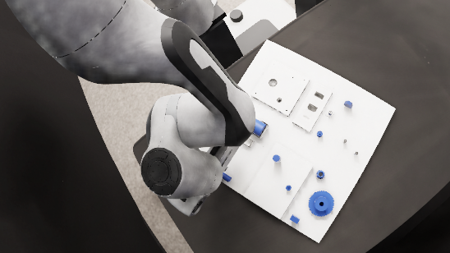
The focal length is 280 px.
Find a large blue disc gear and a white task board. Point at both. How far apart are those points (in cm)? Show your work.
Large blue disc gear: at (316, 207), depth ≈ 62.0 cm
White task board: at (304, 89), depth ≈ 66.8 cm
Offset in the image plane ≈ 28.4 cm
Depth offset = 66.8 - 62.0 = 4.8 cm
Straight-line distance = sqrt(offset in the image plane^2 + depth offset^2) = sqrt(28.4^2 + 4.8^2) = 28.8 cm
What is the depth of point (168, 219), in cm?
152.9
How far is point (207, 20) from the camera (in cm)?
72.0
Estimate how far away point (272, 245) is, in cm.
65.6
